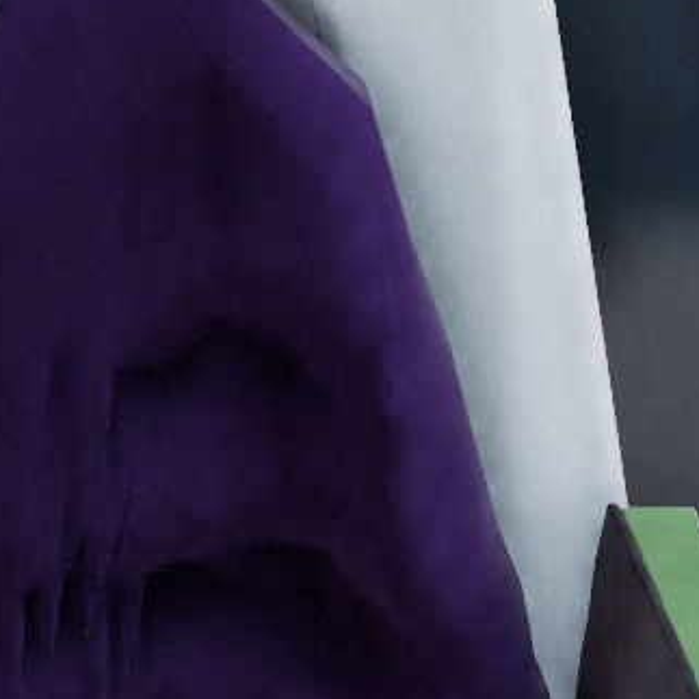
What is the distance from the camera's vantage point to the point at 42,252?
182mm

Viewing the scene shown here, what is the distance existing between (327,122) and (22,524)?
0.165 ft

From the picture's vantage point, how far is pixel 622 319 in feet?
0.755

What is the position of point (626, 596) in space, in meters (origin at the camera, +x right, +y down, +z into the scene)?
(0.025, 0.023, 0.185)

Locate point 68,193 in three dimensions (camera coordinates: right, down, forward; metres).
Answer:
(-0.026, -0.014, 0.180)

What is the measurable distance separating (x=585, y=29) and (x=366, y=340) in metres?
0.060

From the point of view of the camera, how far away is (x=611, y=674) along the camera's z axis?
18.8 centimetres

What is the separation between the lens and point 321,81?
17.3 cm

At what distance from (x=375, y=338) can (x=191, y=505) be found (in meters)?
0.027

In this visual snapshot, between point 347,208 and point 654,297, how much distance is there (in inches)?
2.66

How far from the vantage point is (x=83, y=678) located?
19.7 centimetres

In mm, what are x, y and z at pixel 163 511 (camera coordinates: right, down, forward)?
(-18, 15, 187)

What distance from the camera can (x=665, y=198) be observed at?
8.84 inches

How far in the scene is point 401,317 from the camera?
175 mm

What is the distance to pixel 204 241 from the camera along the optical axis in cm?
17.9

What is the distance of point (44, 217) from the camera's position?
0.182m

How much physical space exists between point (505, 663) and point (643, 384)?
5.5cm
